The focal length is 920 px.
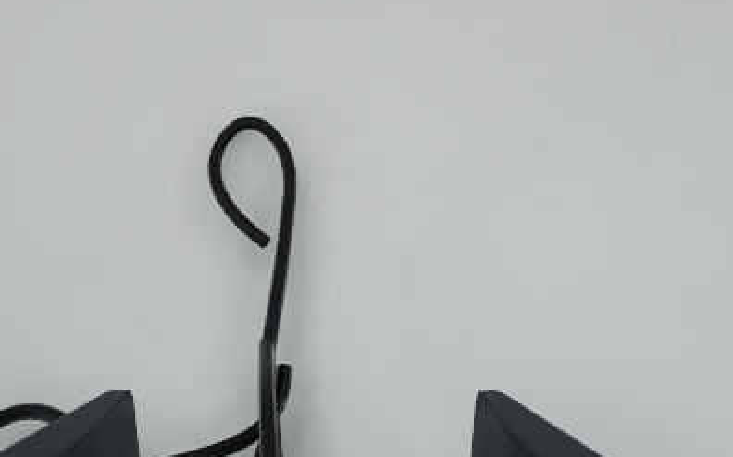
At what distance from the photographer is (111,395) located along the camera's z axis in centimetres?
10.0

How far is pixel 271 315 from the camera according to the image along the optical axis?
6.62 inches

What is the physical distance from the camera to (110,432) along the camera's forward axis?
92 millimetres

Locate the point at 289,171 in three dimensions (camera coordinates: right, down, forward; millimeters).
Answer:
(-16, -12, 190)

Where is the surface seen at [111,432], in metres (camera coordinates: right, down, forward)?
(-0.026, 0.021, 0.093)

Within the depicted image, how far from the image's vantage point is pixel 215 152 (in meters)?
0.19

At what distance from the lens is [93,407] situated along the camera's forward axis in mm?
94

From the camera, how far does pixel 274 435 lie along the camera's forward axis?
14.0 centimetres

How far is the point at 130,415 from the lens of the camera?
10.2 cm

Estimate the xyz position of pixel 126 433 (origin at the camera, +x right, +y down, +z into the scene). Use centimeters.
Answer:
(-2.7, 2.3, 10.0)

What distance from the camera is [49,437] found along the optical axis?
8.3 centimetres

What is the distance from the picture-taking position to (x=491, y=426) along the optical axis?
0.10 meters
